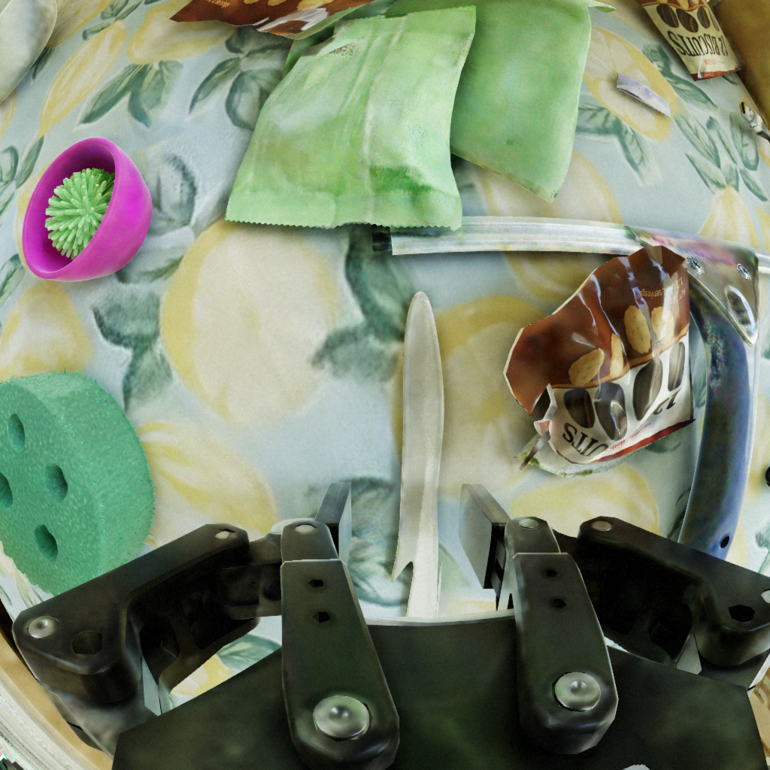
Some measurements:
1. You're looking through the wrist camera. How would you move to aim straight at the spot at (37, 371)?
left: 7 inches / up: 2 inches
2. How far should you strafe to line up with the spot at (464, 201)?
right: 1 inch
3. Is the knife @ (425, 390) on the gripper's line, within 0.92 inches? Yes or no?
no
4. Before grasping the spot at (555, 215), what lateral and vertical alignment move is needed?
right: 2 inches / up: 4 inches
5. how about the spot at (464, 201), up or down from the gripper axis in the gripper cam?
up
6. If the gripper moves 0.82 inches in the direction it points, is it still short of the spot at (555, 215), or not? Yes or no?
no
